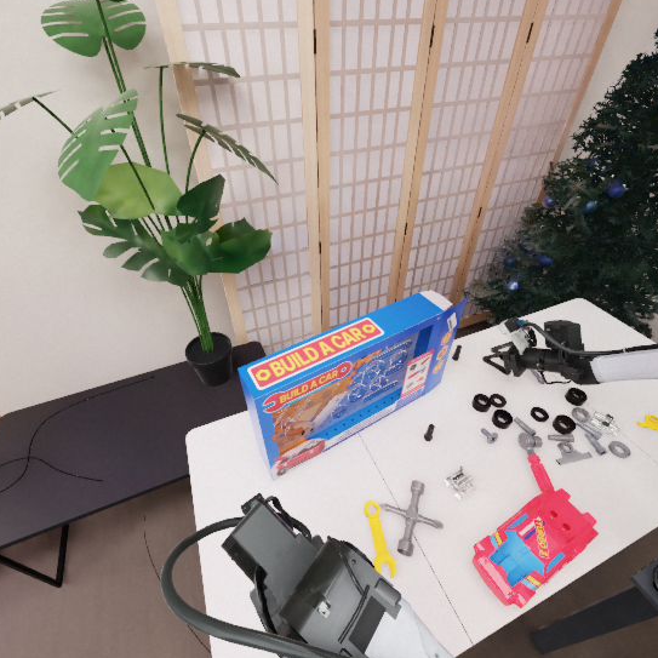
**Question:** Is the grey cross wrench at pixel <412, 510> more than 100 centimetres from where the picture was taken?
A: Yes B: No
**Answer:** B

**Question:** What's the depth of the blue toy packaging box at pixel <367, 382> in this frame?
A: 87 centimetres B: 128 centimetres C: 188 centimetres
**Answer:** A

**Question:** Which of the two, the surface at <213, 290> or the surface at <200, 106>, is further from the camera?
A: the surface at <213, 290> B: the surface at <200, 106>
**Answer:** A

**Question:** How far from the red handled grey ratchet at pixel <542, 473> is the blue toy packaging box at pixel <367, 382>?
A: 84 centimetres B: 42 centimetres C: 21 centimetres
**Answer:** B

